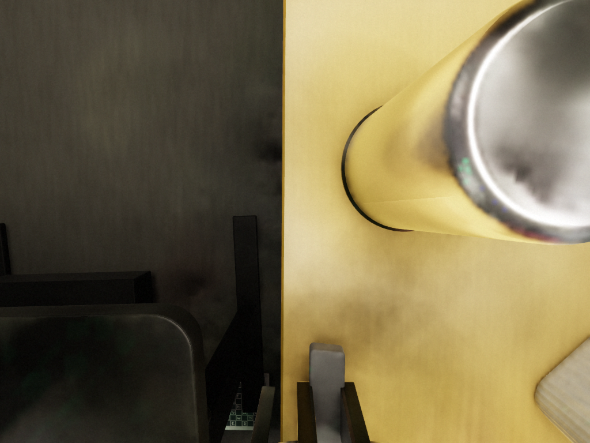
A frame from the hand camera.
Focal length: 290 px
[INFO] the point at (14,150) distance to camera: 874 mm
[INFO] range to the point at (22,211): 890 mm
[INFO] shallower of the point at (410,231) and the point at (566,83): the point at (566,83)
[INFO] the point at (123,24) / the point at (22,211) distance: 648 mm
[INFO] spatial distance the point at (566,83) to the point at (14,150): 1240 mm
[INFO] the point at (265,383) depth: 926 mm
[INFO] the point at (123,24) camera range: 841 mm
